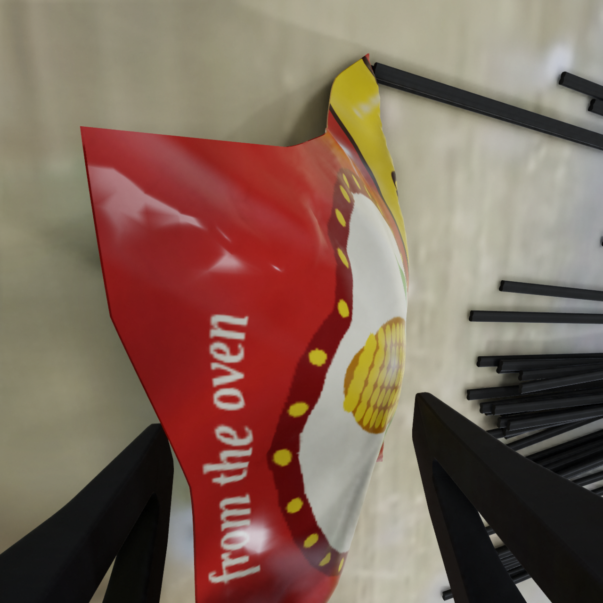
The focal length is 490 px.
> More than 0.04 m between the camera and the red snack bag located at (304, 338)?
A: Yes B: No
A
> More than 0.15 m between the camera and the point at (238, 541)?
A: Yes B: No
B
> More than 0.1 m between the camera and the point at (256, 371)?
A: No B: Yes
A
